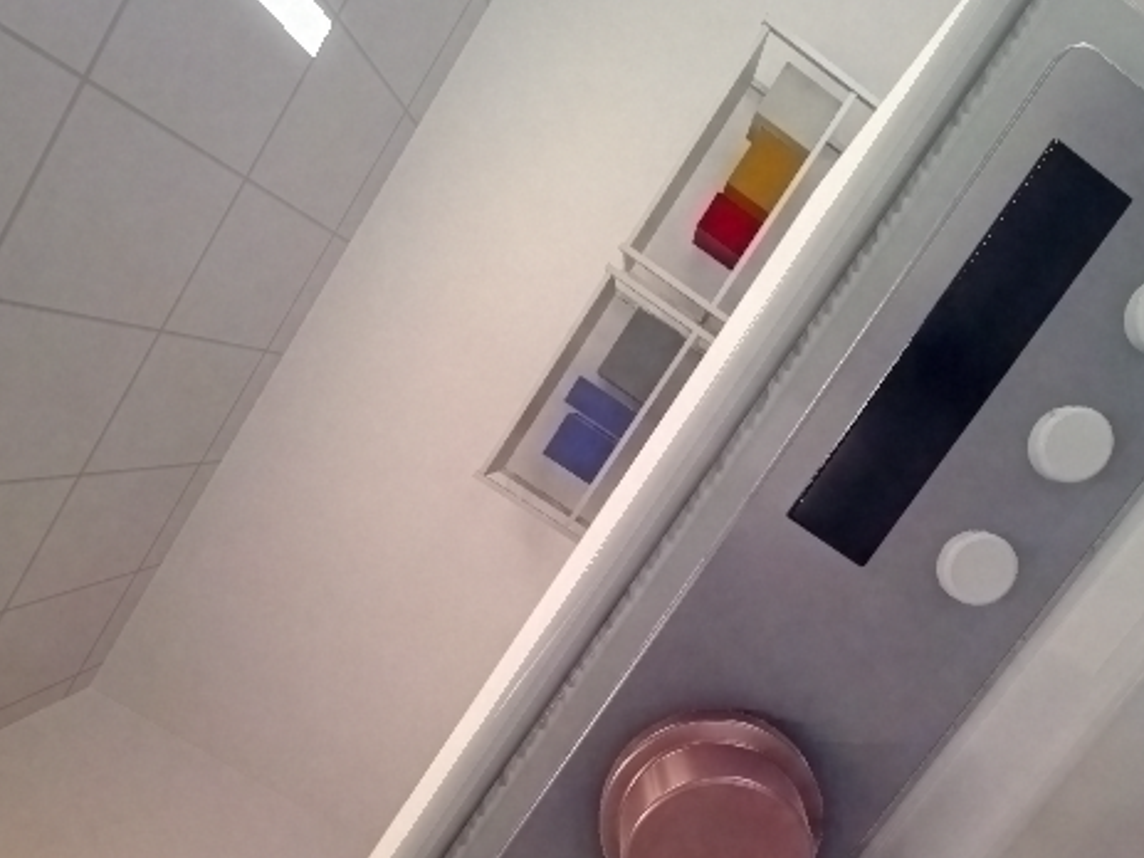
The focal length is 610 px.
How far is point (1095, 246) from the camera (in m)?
0.12
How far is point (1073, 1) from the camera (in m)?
0.12
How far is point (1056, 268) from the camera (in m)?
0.12
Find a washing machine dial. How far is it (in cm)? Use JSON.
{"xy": [754, 807], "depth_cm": 11.8}
